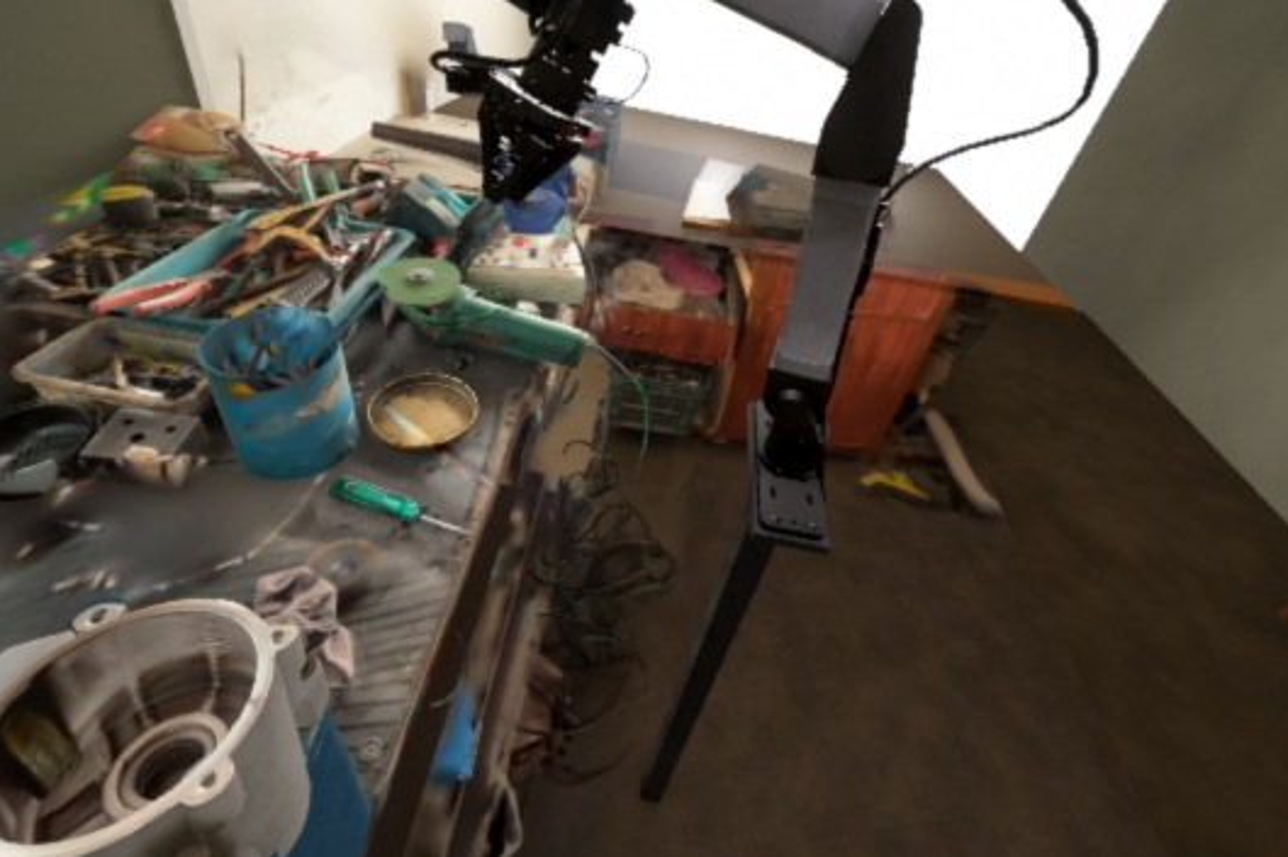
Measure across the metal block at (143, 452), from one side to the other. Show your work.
Real size ~ 7.0 cm
Edge pixels: (140, 484), (149, 411)
Apparent size = sqrt((149 - 140)**2 + (484 - 411)**2) = 74 px
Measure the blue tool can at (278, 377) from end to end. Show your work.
Real size ~ 16.8 cm
Edge pixels: (256, 309), (311, 474)
Apparent size = sqrt((311 - 256)**2 + (474 - 309)**2) = 174 px
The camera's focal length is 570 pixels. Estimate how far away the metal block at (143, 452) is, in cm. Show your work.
Depth = focal length * real size / apparent size = 570 * 7.0 / 74 = 53.9 cm
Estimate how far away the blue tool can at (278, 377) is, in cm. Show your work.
Depth = focal length * real size / apparent size = 570 * 16.8 / 174 = 55.0 cm
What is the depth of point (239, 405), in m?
0.50
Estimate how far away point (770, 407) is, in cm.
60.0
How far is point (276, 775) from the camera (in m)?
0.22
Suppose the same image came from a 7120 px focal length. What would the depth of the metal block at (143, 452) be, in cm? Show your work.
Depth = focal length * real size / apparent size = 7120 * 7.0 / 74 = 673.5 cm
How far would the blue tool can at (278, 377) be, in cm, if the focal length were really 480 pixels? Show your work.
Depth = focal length * real size / apparent size = 480 * 16.8 / 174 = 46.3 cm
